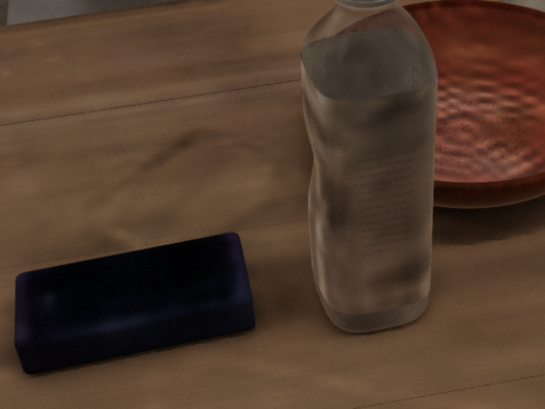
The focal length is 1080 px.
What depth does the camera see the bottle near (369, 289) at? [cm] 58.0cm.
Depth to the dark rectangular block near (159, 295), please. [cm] 60.7cm.
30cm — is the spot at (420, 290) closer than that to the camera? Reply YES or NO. NO.
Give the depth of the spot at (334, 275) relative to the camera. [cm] 57.8cm.
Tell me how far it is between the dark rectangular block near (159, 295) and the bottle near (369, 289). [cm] 11.9cm.
